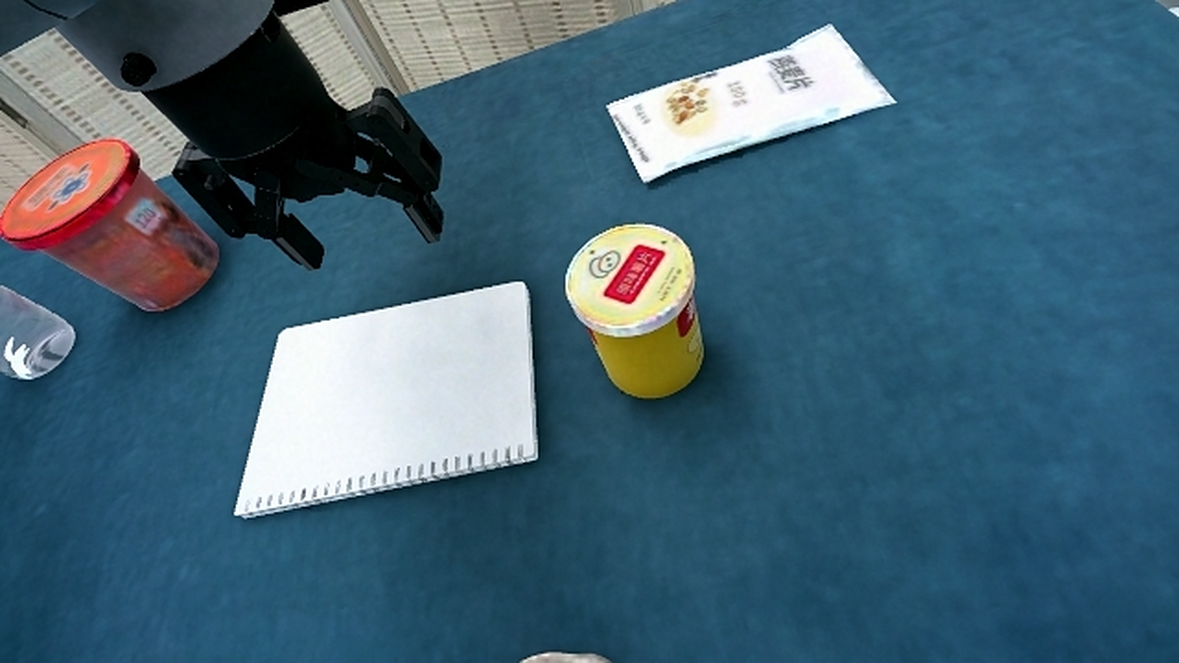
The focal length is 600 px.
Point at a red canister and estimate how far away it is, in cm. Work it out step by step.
Pixel: (155, 231)
Edges: (100, 219), (180, 301)
Size in the image = sqrt((180 - 100)**2 + (301 - 219)**2) = 115 px
Physical size ~ 9.8 cm
Depth = focal length * physical size / size in the image = 600 * 9.8 / 115 = 51.1 cm
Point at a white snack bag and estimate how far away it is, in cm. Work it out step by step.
Pixel: (723, 105)
Edges: (622, 141), (863, 63)
Size in the image = sqrt((863 - 622)**2 + (141 - 63)**2) = 253 px
Physical size ~ 20.9 cm
Depth = focal length * physical size / size in the image = 600 * 20.9 / 253 = 49.6 cm
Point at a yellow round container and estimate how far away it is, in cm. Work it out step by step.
Pixel: (654, 371)
Edges: (604, 367), (701, 338)
Size in the image = sqrt((701 - 604)**2 + (367 - 338)**2) = 101 px
Physical size ~ 6.3 cm
Depth = focal length * physical size / size in the image = 600 * 6.3 / 101 = 37.4 cm
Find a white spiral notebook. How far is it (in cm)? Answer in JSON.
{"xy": [437, 354], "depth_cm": 43.0}
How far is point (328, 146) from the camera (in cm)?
33.5
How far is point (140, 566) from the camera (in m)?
0.41
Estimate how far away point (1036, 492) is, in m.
0.30
